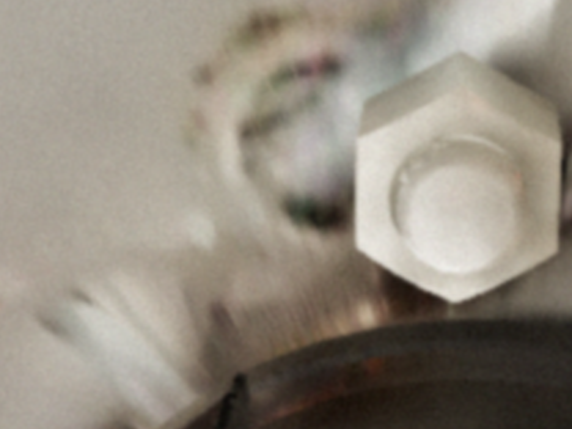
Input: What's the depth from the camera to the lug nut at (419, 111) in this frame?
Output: About 6.2 in.
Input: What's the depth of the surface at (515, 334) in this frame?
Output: About 6.9 in.
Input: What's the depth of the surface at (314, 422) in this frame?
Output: About 6.9 in.
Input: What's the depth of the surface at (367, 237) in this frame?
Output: About 6.4 in.
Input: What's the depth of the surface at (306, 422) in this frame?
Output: About 6.9 in.
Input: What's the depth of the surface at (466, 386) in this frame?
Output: About 6.9 in.
